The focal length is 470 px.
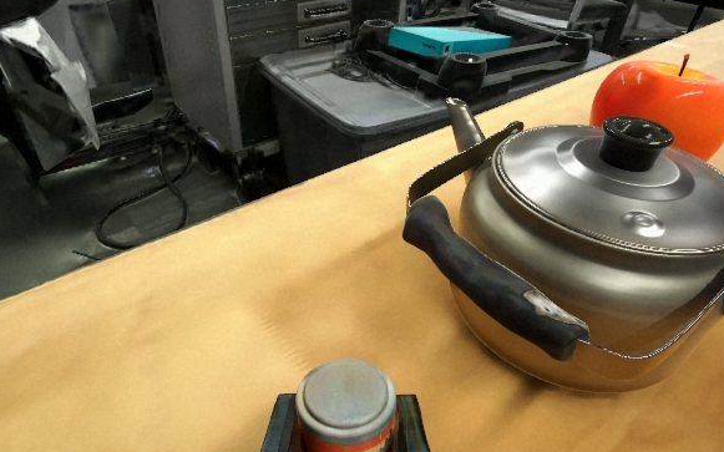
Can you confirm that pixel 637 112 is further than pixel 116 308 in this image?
Yes

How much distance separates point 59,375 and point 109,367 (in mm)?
19

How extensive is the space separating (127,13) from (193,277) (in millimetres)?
1505

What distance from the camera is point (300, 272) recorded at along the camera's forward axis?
247 millimetres

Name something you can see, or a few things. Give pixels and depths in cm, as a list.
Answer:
- small cylinder (335, 396): 12.4 cm
- silver lid (667, 187): 17.4 cm
- metal kettle (651, 323): 16.3 cm

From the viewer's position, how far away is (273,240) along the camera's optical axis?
0.872ft

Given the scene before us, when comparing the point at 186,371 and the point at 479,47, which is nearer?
the point at 186,371

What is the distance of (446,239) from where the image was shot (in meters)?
0.174

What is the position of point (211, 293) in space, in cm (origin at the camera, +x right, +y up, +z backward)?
(-7.5, -3.4, -23.1)

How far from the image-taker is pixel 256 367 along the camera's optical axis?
199mm

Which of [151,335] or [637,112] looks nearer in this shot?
[151,335]

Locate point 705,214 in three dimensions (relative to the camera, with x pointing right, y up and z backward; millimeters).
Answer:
(121, 4, -168)

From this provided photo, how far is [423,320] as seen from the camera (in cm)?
22.5

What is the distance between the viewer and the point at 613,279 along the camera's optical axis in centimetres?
16.2

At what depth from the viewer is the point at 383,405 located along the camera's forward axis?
0.122 meters

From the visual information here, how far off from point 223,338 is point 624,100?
0.842 ft

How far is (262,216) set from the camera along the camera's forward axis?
11.18 inches

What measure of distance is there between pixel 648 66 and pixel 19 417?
358mm
